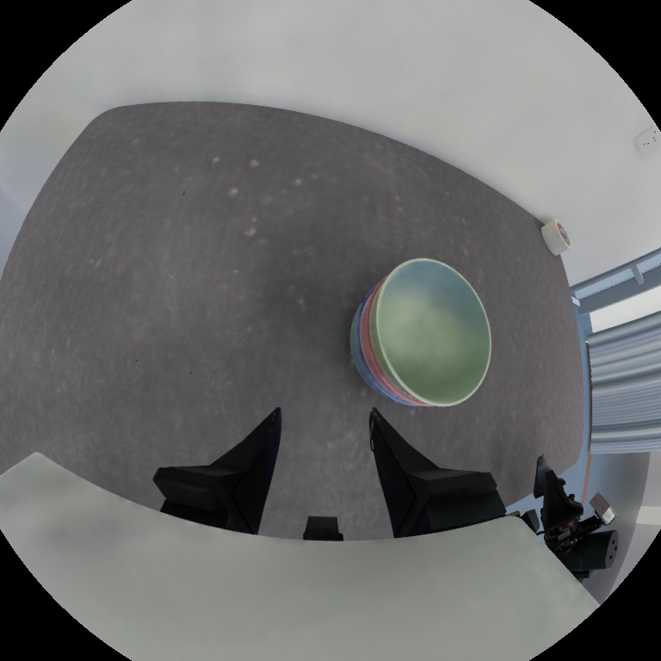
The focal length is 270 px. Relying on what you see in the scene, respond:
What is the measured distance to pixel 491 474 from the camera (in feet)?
0.239

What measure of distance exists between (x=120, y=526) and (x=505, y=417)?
52.5cm

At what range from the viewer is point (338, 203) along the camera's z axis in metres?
0.379

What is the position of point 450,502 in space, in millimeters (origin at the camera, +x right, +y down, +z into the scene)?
(40, 58, 70)

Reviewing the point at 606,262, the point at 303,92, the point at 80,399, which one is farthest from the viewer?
the point at 606,262

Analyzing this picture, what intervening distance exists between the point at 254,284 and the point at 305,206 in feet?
0.477

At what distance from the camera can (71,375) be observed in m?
0.213

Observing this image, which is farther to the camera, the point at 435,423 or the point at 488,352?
the point at 435,423

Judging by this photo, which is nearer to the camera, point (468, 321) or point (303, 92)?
point (468, 321)

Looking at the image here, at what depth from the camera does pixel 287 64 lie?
30.8 cm

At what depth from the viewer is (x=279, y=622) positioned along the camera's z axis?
0.010m

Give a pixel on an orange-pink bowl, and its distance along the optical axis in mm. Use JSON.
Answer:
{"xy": [364, 346], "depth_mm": 244}

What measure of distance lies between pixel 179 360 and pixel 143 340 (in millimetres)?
53

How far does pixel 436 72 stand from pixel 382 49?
0.111 m

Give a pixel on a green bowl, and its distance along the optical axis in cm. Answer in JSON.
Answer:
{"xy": [453, 330], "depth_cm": 30.0}

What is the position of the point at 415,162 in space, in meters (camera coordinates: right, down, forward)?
(0.183, -0.363, 0.473)

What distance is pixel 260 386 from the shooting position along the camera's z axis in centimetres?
28.8

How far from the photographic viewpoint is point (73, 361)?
8.58 inches

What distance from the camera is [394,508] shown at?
0.335 ft
